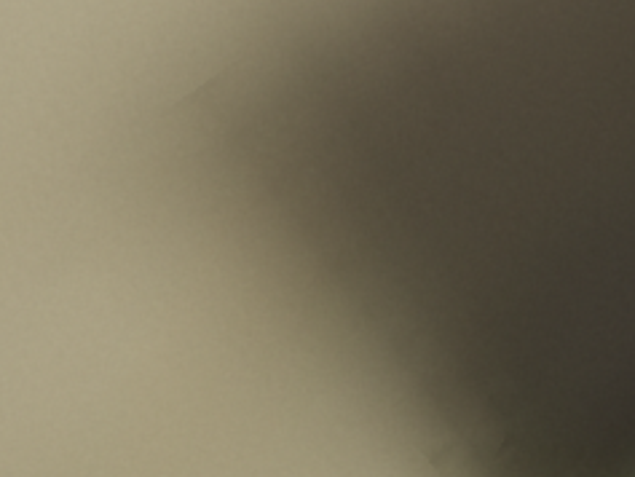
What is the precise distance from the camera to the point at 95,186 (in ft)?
2.32

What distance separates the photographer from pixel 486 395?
0.84m

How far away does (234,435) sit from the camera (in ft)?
2.60

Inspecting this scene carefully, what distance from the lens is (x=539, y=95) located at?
0.76m

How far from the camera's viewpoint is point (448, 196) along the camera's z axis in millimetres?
771

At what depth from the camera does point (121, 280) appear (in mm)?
732

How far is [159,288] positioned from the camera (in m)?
0.74

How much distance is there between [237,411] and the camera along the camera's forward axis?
30.93 inches

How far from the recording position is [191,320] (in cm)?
75.4
